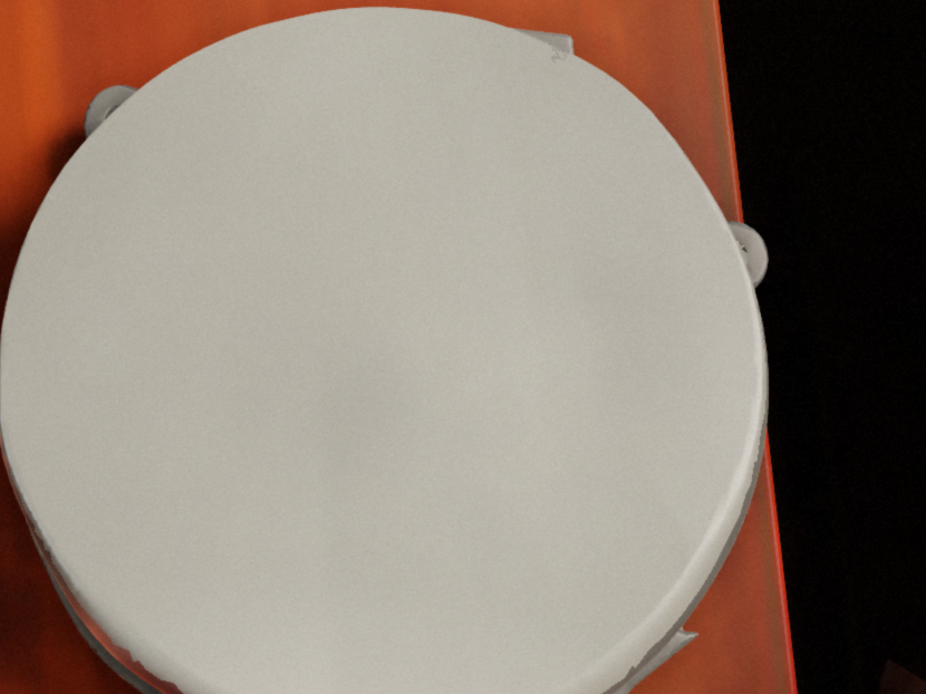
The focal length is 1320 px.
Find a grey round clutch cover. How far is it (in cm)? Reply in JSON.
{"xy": [392, 340], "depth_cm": 19.9}
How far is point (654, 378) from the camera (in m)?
0.198
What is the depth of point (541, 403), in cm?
19.8
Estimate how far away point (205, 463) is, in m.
0.197
